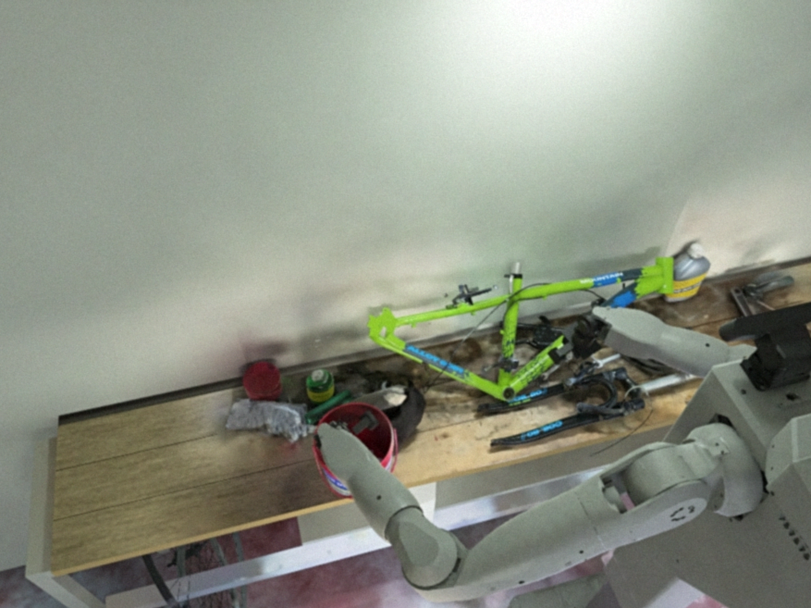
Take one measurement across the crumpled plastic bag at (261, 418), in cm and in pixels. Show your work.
True size: about 22.5 cm
Edges: (229, 415), (305, 422)
Size in pixels = sqrt((305 - 229)^2 + (422 - 415)^2) = 76 px
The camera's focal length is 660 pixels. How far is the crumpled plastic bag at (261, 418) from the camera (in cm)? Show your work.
Depth = focal length * true size / size in pixels = 660 * 22.5 / 76 = 195.4 cm
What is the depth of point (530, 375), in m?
1.89
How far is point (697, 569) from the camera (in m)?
1.30
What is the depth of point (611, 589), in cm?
181.1
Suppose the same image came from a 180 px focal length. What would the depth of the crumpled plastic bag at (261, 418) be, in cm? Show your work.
Depth = focal length * true size / size in pixels = 180 * 22.5 / 76 = 53.3 cm
